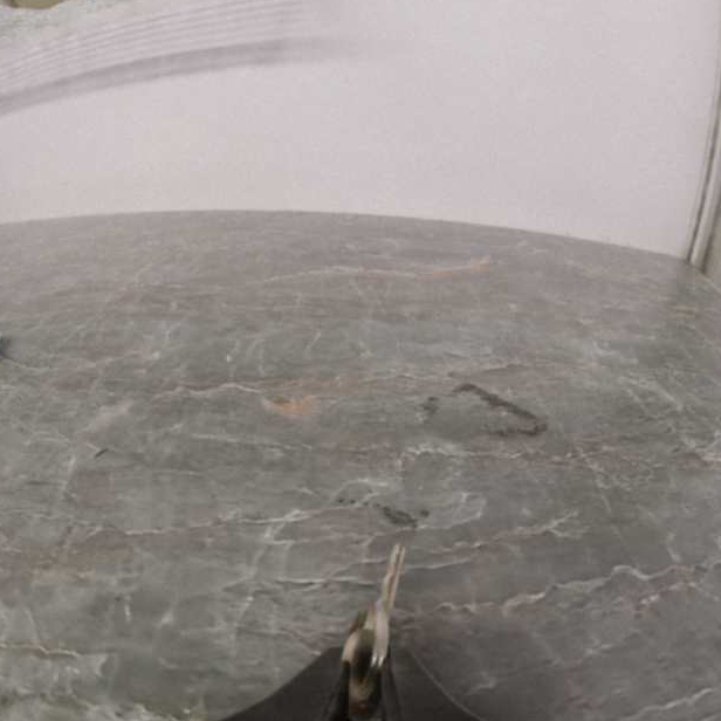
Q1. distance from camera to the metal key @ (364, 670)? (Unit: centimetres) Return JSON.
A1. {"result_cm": 6.6}

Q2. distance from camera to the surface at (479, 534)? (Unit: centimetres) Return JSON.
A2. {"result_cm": 12.5}

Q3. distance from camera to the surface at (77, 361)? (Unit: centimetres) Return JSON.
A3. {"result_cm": 20.0}

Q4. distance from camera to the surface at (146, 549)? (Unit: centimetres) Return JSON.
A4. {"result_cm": 11.6}

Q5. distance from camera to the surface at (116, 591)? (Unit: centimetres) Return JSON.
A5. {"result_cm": 10.2}

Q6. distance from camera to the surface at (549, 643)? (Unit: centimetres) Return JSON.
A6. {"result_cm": 9.3}

